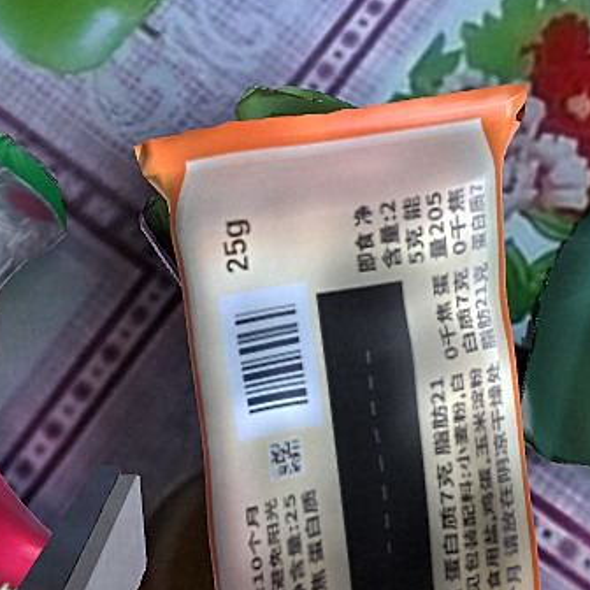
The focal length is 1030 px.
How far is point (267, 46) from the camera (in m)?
0.234
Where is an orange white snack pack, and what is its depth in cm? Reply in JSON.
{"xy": [367, 397], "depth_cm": 17.9}
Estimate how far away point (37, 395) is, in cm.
21.6
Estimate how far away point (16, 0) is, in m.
0.237
